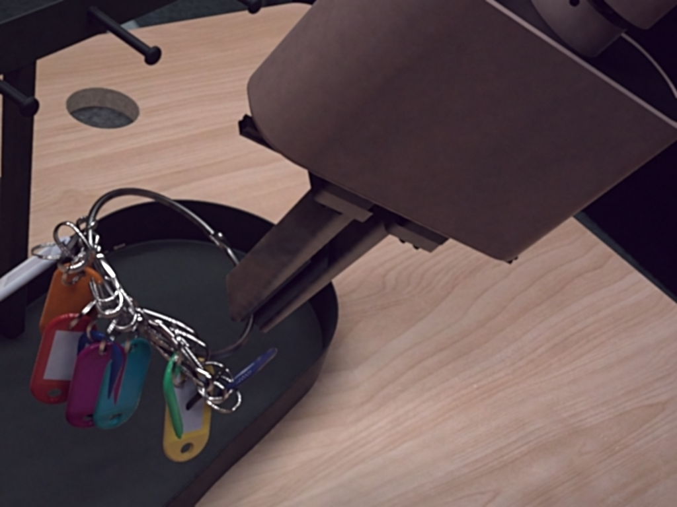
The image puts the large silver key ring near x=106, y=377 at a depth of 45.4 cm.
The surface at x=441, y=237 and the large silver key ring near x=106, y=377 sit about 15.0 cm from each other.
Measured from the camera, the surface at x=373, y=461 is 57.6 cm away.
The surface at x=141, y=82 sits 79.6 cm from the camera.
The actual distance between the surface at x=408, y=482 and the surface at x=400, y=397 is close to 5.9 cm.
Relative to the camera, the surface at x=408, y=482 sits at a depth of 57.1 cm.
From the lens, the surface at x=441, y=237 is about 46.0 cm away.
